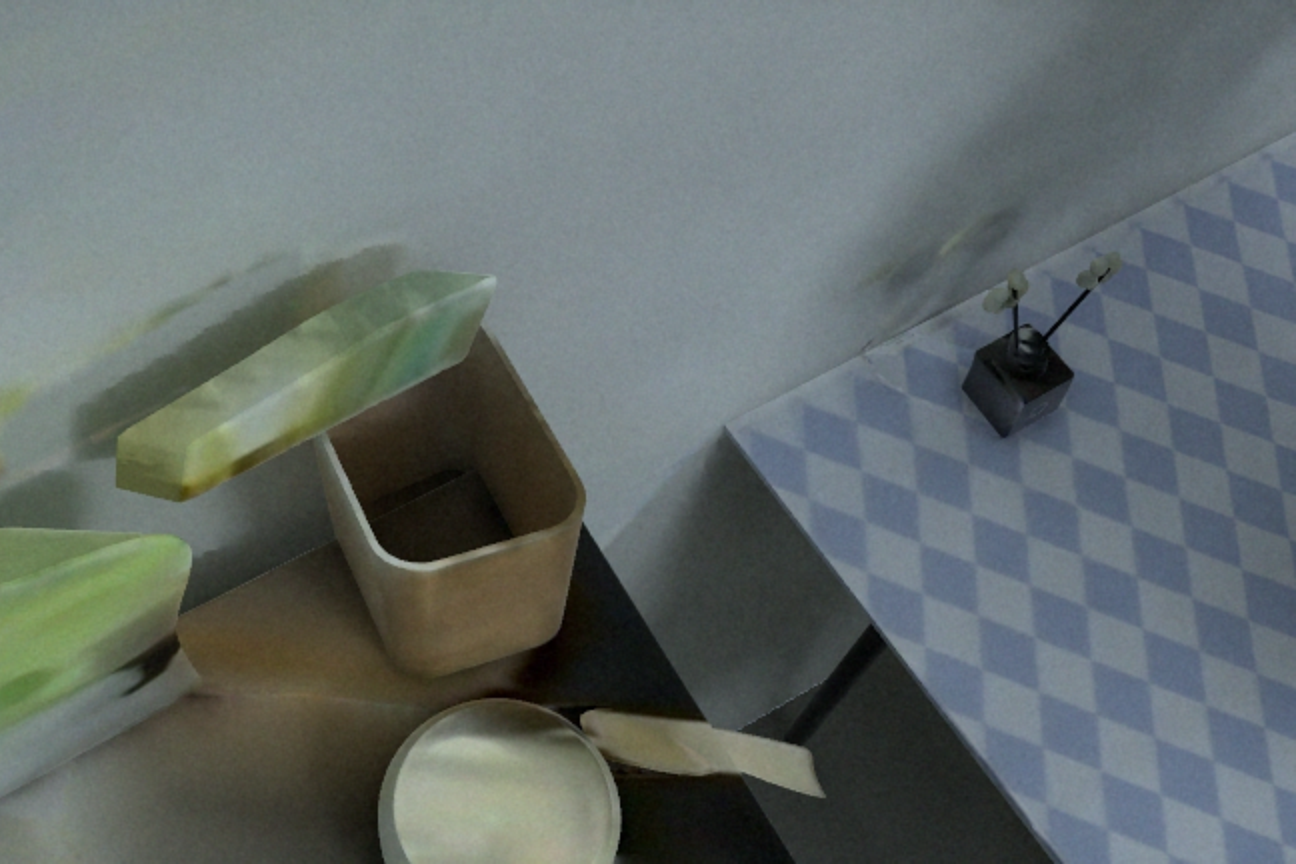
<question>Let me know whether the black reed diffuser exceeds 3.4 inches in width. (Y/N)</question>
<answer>N</answer>
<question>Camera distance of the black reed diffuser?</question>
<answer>41.8 inches</answer>
